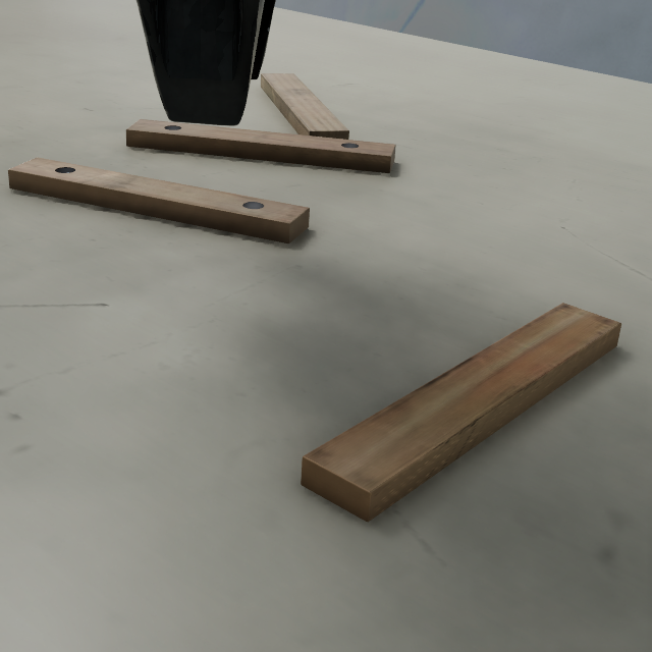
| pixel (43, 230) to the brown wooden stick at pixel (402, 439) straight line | 16.7cm. |
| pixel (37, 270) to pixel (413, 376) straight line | 12.0cm. |
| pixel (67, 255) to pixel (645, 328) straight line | 17.3cm. |
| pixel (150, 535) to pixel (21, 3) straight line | 61.2cm. |
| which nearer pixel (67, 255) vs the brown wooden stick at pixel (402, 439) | The brown wooden stick at pixel (402, 439). |
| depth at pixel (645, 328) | 28.6cm. |
